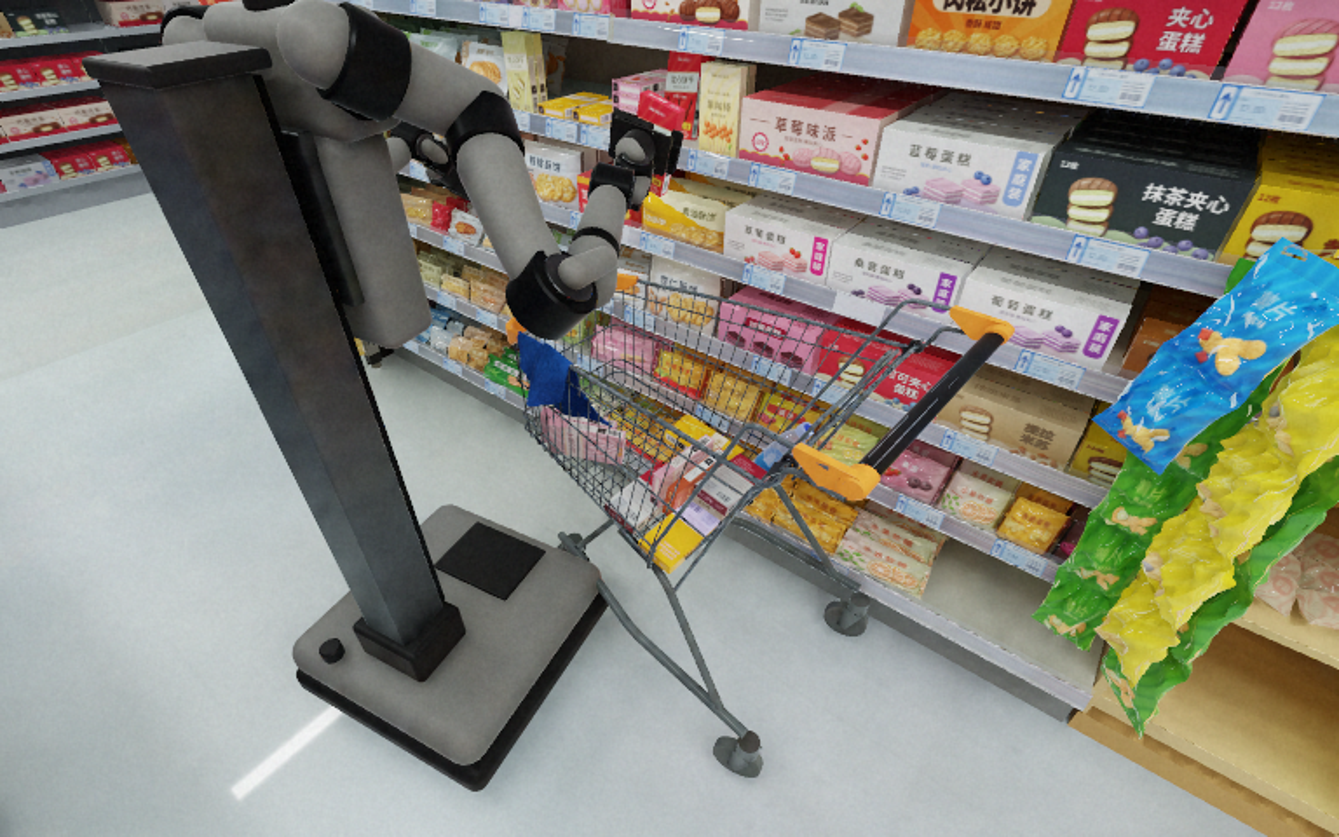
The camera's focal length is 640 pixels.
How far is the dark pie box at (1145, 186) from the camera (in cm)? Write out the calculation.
True span ≈ 10.1 cm
Edge pixels: (1137, 233), (1152, 155)
Apparent span = √((1152 − 1137)² + (233 − 155)²) = 79 px
Distance from the camera = focal length × true span ÷ apparent span = 640 × 10.1 ÷ 79 = 81.8 cm
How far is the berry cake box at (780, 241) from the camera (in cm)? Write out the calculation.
True span ≈ 9.4 cm
Edge pixels: (775, 263), (787, 214)
Apparent span = √((787 − 775)² + (263 − 214)²) = 50 px
Distance from the camera = focal length × true span ÷ apparent span = 640 × 9.4 ÷ 50 = 120.3 cm
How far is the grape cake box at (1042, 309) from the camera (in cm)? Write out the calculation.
True span ≈ 9.2 cm
Edge pixels: (1034, 341), (1050, 284)
Apparent span = √((1050 − 1034)² + (341 − 284)²) = 59 px
Distance from the camera = focal length × true span ÷ apparent span = 640 × 9.2 ÷ 59 = 99.8 cm
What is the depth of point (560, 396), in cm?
109.4
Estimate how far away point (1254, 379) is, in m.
0.752
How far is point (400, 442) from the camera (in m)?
2.071
